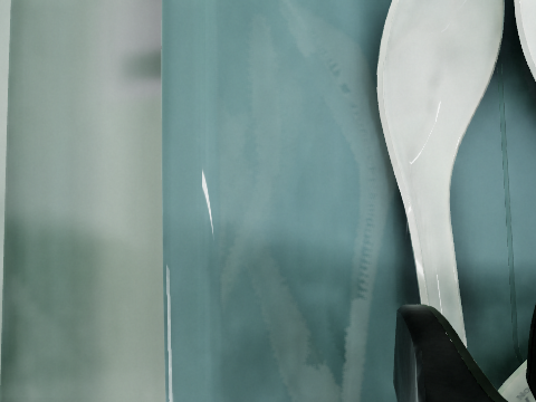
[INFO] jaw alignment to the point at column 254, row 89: 5 centimetres to the left / 5 centimetres up
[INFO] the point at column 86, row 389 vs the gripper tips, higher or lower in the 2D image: lower
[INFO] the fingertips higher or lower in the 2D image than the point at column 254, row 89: lower
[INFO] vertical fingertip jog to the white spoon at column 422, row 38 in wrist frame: 6 centimetres up
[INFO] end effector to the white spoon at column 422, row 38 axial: 8 centimetres
